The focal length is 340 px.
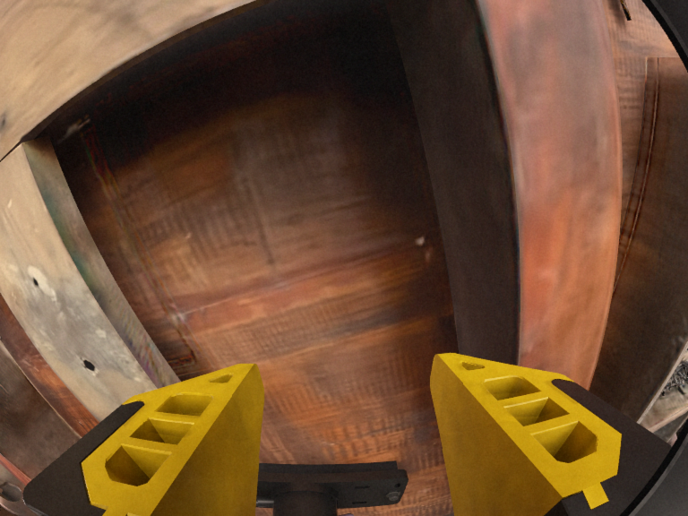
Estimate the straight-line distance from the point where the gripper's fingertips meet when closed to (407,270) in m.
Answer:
0.12

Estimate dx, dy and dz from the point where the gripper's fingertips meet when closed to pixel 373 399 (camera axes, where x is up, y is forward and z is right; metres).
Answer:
(-0.075, 0.152, 0.022)

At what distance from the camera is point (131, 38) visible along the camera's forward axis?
84mm

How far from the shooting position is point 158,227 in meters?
0.18

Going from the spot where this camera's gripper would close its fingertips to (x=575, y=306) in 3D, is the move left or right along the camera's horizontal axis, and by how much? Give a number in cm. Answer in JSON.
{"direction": "right", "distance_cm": 9.2}

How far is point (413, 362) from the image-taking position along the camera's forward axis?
0.23 m

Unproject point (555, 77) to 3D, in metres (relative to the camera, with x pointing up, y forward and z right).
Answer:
(0.053, 0.076, 0.062)

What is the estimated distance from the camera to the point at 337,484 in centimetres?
26.7

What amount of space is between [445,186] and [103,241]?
0.20m

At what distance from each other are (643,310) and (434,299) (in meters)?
0.16

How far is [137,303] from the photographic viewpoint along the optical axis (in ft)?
0.65

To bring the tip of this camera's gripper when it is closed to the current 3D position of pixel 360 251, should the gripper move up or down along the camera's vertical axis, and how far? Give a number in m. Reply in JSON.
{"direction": "up", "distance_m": 0.038}

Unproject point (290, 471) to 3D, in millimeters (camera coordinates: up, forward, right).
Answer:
(-203, 276, -51)

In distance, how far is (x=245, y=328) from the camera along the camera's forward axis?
211 millimetres

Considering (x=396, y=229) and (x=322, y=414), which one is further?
(x=322, y=414)

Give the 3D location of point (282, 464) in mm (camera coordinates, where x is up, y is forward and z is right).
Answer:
(-199, 283, -59)

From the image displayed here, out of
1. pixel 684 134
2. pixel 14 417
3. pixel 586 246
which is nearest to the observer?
pixel 586 246

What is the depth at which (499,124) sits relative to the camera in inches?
3.39

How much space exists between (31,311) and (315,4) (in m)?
0.22

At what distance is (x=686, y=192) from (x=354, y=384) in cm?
27.0

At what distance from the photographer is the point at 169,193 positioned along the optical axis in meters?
0.17

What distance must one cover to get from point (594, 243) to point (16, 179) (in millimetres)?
240

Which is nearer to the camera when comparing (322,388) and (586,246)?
(586,246)

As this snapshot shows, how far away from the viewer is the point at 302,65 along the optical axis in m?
0.15

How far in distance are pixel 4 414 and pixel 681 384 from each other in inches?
26.39

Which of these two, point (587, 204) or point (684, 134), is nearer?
point (587, 204)

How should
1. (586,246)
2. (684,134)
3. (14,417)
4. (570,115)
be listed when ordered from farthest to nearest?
(14,417) > (684,134) > (586,246) > (570,115)
